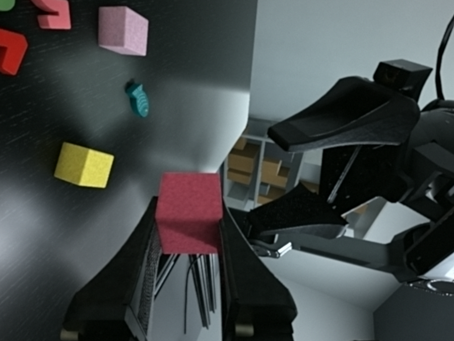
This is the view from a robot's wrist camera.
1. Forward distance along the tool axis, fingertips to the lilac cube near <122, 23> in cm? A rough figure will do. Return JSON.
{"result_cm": 16}
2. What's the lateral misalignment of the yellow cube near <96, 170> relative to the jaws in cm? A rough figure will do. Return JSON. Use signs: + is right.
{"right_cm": -9}
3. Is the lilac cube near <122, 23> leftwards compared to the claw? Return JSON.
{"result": true}
